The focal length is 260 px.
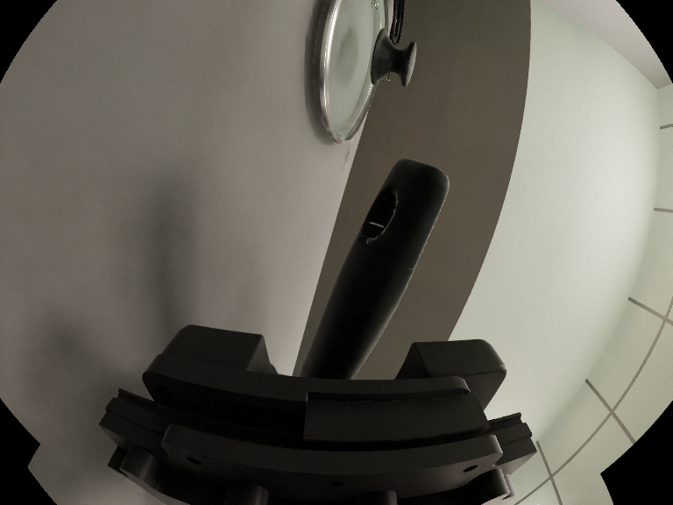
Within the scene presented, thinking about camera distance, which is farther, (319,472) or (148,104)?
(148,104)

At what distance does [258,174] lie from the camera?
0.481 ft

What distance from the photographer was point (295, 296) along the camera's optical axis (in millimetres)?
322

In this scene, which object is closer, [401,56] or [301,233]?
[401,56]

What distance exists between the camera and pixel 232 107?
0.10 metres

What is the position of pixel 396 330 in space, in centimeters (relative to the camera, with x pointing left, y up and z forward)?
(-19.2, -24.8, 79.2)

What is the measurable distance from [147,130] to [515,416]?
12.5cm

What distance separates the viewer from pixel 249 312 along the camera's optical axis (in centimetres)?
19.8

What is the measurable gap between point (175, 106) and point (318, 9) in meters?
0.13

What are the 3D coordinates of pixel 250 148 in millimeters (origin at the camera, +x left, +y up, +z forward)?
(47, 56, 127)

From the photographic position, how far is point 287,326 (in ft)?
1.09

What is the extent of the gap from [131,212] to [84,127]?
35 mm

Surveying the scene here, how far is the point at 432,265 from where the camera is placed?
0.73m

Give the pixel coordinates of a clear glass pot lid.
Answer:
[359,44]

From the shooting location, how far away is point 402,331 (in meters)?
0.79

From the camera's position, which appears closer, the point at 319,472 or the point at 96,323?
the point at 319,472

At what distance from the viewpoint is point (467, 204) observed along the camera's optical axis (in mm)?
673

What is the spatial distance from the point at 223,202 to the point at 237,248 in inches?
1.46

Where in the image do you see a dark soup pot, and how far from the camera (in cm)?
(403,236), 6.9 cm
